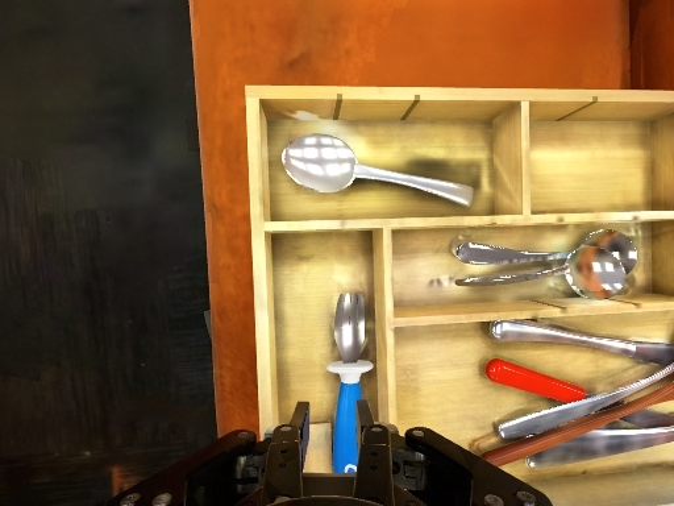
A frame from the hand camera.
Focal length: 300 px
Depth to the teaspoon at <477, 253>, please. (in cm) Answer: 22.9
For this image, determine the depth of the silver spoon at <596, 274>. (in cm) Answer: 23.7
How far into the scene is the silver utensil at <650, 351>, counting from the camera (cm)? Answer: 24.6
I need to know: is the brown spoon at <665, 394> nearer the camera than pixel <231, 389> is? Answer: yep
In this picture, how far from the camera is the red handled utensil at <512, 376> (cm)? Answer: 22.7
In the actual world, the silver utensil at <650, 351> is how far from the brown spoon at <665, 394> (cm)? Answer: 3.2
